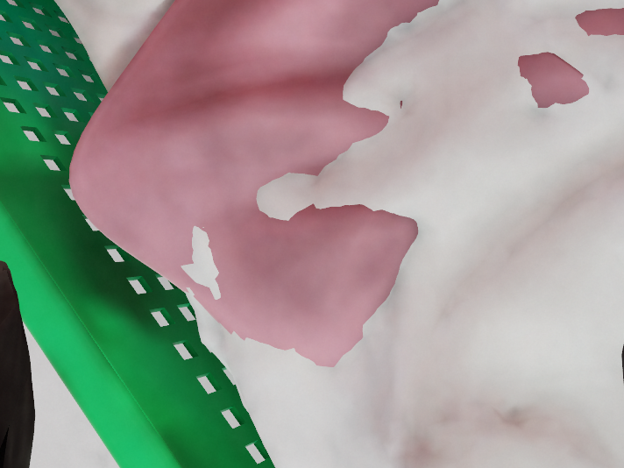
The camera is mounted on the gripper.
(1) Is the surface at (497, 149) or the surface at (23, 294) the nearer one? Reply in plain English.
Solution: Going with the surface at (497, 149).
(2) The surface at (343, 407) — depth? Use cm. Reply in plain English.
Solution: 26.4 cm.
(3) Could you tell me how far apart the surface at (478, 320) and the surface at (343, 407) really are? Use cm. Reply in plain English.
Solution: Roughly 4.0 cm in a straight line.
(4) please estimate depth for the surface at (439, 74)
Use cm. Reply in plain English.
Solution: It's about 25.7 cm away.
(5) What's the camera depth reading for the surface at (312, 419)? Use cm. Reply in plain English.
Solution: Approximately 27.1 cm.
